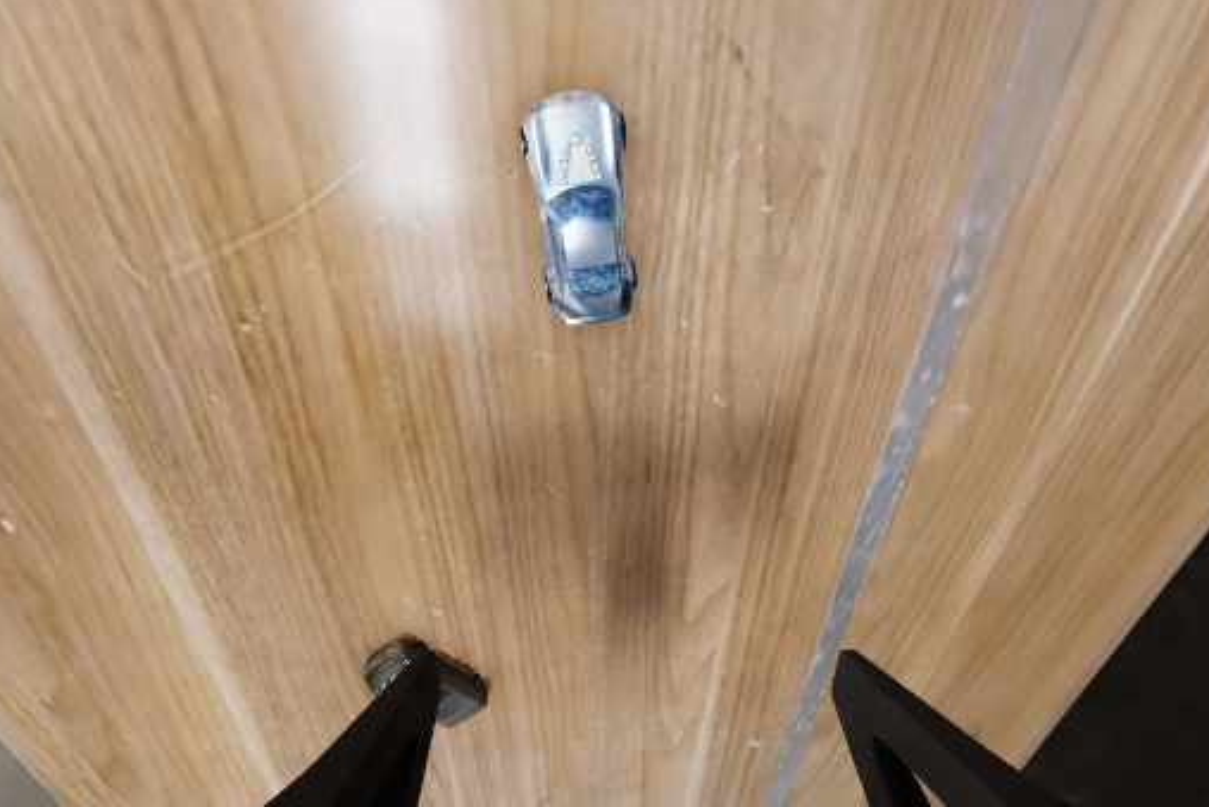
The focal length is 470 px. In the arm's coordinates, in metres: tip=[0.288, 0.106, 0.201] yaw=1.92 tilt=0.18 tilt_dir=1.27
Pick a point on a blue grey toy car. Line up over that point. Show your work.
Blue grey toy car: pixel (569, 213)
Spot straight below the gripper: (575, 415)
Gap right in the picture: about -0.002 m
Gap up in the picture: about 0.087 m
Picture right, in the arm's axes = (cos(yaw), sin(yaw)) = (cos(1.92), sin(1.92)) = (-0.342, 0.940)
Picture up, in the arm's axes = (-sin(yaw), cos(yaw)) = (-0.940, -0.342)
Move = gap right * picture right + gap up * picture up = -0.002 * (-0.342, 0.940) + 0.087 * (-0.940, -0.342) = (-0.081, -0.032) m
Goal = tip + move = (0.288, 0.106) + (-0.081, -0.032) = (0.207, 0.074) m
Length of the move = sqrt((-0.081)^2 + (-0.032)^2) = 0.087 m
Lined up already (within 0.02 m)? 0.087 >= 0.02, so no
